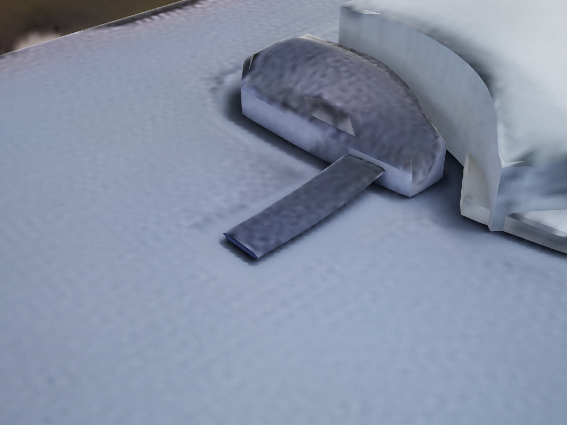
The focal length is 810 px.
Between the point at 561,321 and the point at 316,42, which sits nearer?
the point at 561,321

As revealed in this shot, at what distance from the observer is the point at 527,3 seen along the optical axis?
0.679ft

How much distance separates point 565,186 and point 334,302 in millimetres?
55

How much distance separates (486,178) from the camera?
0.586ft

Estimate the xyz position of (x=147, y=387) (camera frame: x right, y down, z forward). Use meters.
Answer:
(-0.023, 0.030, 0.140)

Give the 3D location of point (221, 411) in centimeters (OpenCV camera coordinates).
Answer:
(-1.0, 3.3, 13.6)

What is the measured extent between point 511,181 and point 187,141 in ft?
0.27

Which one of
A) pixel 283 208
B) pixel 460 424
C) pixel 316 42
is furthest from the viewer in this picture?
pixel 316 42

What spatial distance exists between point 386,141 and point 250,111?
0.04 meters

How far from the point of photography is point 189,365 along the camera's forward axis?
0.472ft

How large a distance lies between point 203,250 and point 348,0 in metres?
0.14

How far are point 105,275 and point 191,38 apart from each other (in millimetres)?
113

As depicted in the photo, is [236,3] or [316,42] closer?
[316,42]

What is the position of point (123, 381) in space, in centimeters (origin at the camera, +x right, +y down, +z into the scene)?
(-2.8, 2.9, 14.1)

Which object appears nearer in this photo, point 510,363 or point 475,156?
point 510,363

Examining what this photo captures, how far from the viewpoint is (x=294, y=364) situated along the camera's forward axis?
0.472 ft

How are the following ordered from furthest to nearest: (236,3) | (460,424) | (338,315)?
(236,3) > (338,315) > (460,424)

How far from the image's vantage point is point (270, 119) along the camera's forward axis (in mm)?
206

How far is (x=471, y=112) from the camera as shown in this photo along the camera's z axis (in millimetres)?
186

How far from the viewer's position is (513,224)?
0.17m

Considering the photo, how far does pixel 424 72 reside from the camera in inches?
7.89

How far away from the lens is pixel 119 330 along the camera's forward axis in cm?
15.1

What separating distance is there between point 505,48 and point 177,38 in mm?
110
